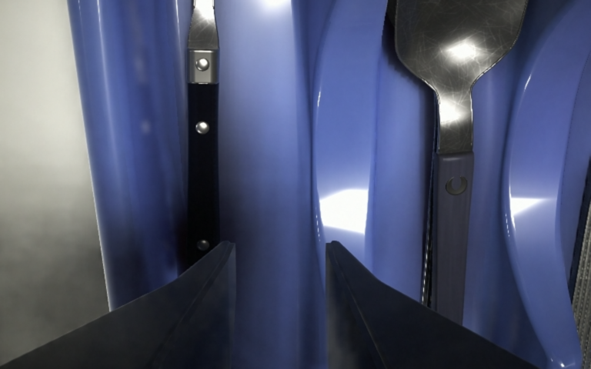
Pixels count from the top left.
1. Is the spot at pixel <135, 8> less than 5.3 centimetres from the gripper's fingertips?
no
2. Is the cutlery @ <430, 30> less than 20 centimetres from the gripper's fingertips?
yes
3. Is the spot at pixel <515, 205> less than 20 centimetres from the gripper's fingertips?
yes
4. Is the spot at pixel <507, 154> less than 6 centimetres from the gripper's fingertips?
no
